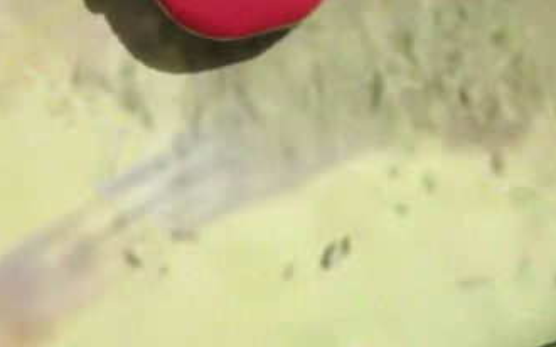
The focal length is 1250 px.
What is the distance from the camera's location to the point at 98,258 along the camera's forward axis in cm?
21.8

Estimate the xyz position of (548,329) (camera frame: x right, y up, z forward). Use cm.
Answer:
(4.6, -2.7, 21.2)

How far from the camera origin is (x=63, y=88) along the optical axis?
21.3 centimetres

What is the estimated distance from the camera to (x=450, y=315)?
0.701 feet

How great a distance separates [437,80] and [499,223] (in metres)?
0.03

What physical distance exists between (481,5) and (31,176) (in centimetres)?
8.2

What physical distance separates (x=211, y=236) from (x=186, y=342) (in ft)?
0.06

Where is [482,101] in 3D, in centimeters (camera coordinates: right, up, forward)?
(3.4, 1.2, 20.7)

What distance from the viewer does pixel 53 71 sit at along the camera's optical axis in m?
0.21

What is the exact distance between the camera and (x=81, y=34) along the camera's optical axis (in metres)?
0.21

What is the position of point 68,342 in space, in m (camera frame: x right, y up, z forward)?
(-0.037, -0.030, 0.221)

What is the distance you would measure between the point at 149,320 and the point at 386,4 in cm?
6.9

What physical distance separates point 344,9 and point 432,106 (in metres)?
0.02

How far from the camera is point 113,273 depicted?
0.22 m

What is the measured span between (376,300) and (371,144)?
0.089 feet

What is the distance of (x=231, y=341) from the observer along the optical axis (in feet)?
0.72

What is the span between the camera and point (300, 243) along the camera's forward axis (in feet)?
0.70

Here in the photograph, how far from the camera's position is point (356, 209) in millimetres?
212
